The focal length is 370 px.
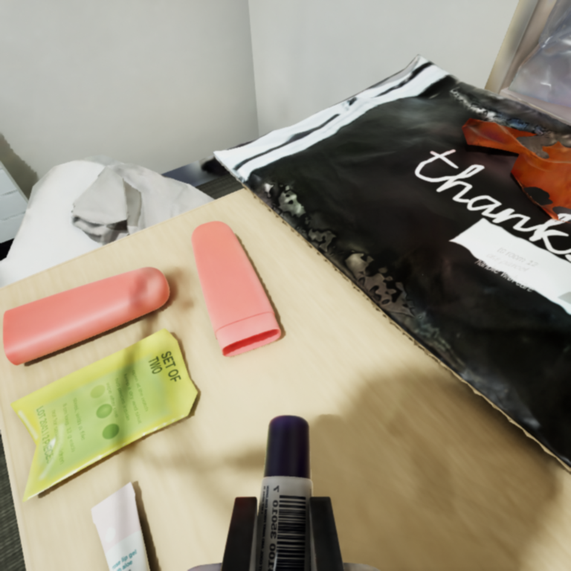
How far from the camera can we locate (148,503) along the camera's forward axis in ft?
0.652

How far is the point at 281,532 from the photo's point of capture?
0.117 m

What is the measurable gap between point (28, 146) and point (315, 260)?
1.231 metres

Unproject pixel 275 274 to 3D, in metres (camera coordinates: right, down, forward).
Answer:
(-0.008, -0.008, 0.293)

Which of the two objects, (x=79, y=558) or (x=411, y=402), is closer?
(x=79, y=558)

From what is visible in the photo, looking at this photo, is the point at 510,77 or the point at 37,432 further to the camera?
the point at 510,77

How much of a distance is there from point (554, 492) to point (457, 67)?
2.530ft

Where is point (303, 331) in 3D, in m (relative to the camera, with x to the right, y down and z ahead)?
(0.013, 0.032, 0.261)

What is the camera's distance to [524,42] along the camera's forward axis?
15.73 inches

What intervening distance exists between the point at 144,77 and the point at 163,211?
2.076ft

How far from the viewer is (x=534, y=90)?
0.418 m

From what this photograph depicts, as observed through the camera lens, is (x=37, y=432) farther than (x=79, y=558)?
Yes

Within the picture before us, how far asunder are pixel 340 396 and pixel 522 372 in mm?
105

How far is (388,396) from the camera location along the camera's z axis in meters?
0.232

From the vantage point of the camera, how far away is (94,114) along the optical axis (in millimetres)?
1179

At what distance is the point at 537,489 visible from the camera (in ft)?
0.657

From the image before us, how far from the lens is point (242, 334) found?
9.36 inches

